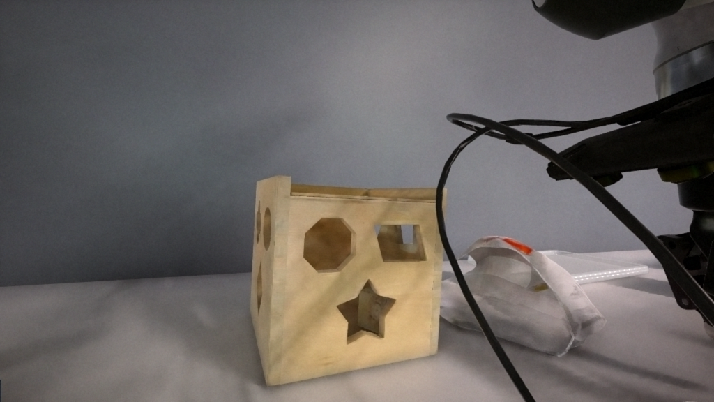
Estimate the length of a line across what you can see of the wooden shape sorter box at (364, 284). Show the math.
Actual span ≈ 17.2 cm
Edge pixels: (251, 279), (441, 289)
Apparent span = √((441 − 251)² + (289 − 279)²) = 190 px
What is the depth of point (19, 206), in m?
0.38
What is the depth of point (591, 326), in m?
0.29
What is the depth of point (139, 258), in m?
0.43
